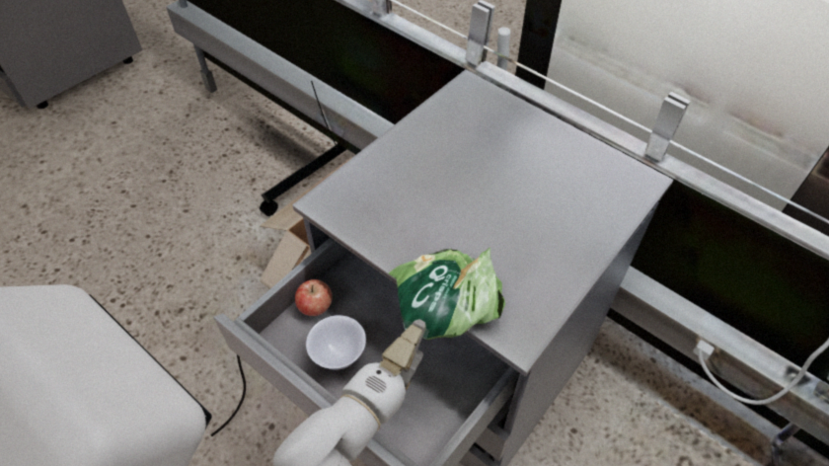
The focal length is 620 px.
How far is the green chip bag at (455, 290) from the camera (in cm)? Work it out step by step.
True span ≈ 18.6 cm
Opposite edges: (399, 306), (498, 279)
Apparent span = √((498 - 399)² + (306 - 279)²) = 103 px
Depth = focal length × true span / apparent span = 620 × 18.6 / 103 = 112.0 cm
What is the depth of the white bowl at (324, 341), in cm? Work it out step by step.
True span ≈ 12.4 cm
Opposite edges: (314, 363), (357, 320)
Apparent span = √((357 - 314)² + (363 - 320)²) = 61 px
Depth = focal length × true span / apparent span = 620 × 12.4 / 61 = 126.0 cm
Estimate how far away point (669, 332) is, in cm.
167.2
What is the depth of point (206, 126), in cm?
255.0
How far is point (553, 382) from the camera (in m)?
1.561
